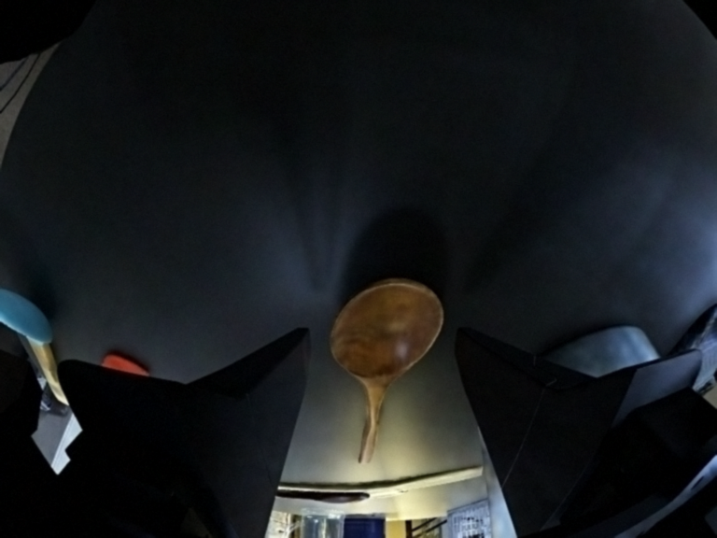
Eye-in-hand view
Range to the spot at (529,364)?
67mm
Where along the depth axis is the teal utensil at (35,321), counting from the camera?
107mm
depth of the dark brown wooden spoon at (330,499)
326mm
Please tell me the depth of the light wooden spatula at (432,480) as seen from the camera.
293mm
